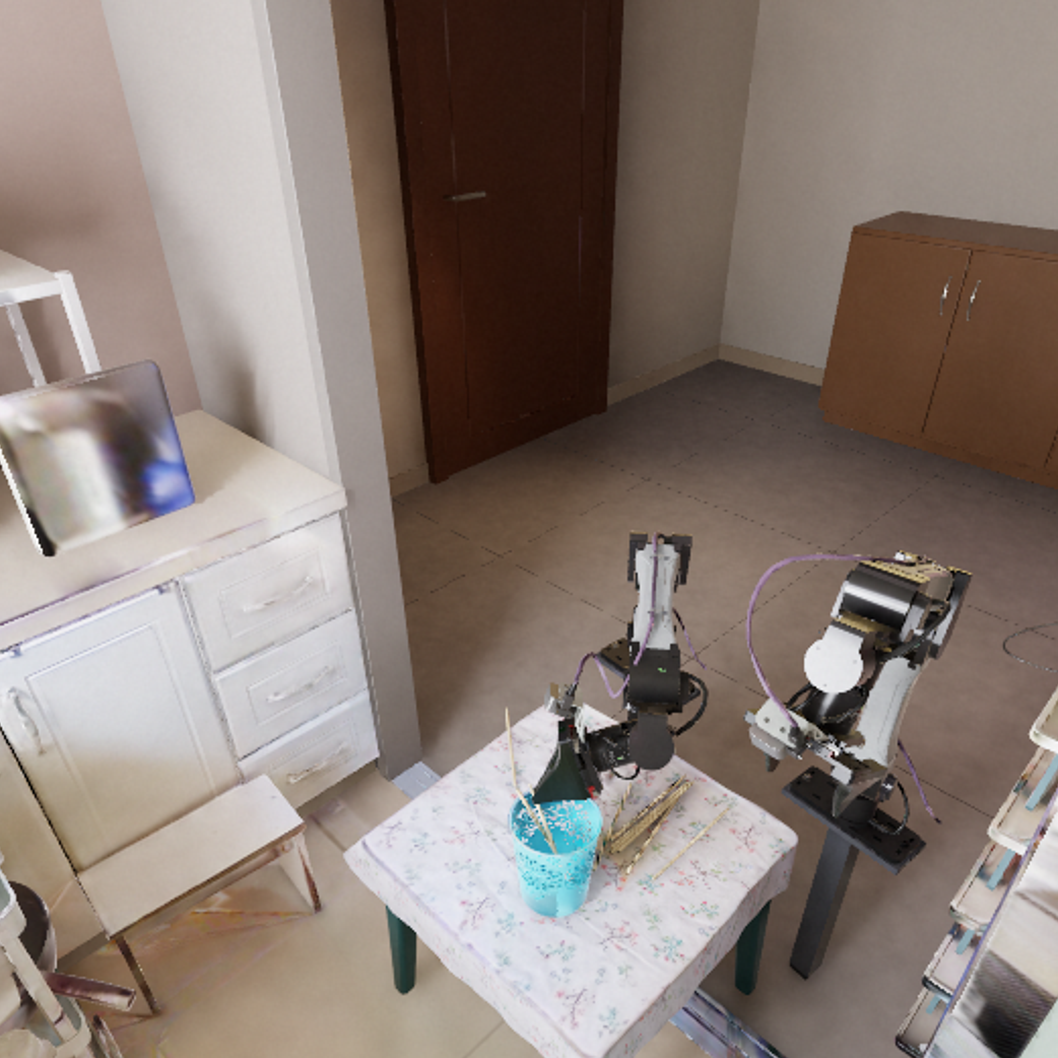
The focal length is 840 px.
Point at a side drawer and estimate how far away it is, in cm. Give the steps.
Location: (293, 561)
Edge pixels: (195, 626), (347, 563)
Span in the image = √((347 - 195)² + (626 - 563)²) = 165 px
Actual span ≈ 31.1 cm
Distance from the camera = focal length · actual span / span in the image = 840 · 31.1 / 165 = 158.3 cm
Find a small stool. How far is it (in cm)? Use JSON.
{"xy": [128, 910], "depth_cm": 142.3}
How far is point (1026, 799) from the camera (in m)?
1.079
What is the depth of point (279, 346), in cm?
151.3
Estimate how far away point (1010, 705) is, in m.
2.174
